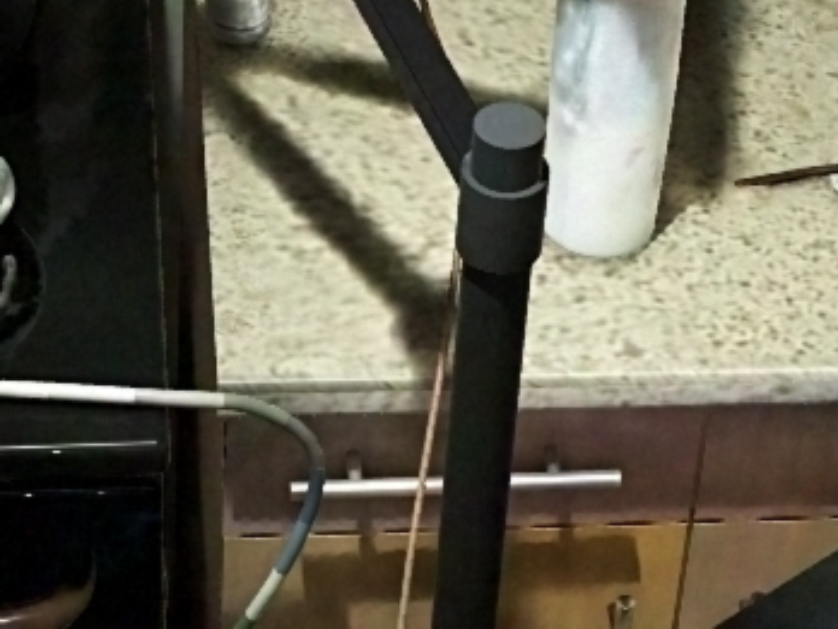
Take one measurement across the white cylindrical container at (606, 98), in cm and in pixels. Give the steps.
Actual size ≈ 7.2 cm
Endpoints: (549, 92), (673, 105)
Apparent size = √((673 - 549)² + (105 - 92)²) = 125 px
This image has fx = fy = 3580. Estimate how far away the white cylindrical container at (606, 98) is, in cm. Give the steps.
Depth = focal length · actual size / apparent size = 3580 · 7.2 / 125 = 206.2 cm
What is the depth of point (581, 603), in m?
2.203
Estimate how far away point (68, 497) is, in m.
1.937
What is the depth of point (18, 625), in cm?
191.6
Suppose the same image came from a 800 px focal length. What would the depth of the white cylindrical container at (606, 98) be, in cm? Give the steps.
Depth = focal length · actual size / apparent size = 800 · 7.2 / 125 = 46.1 cm
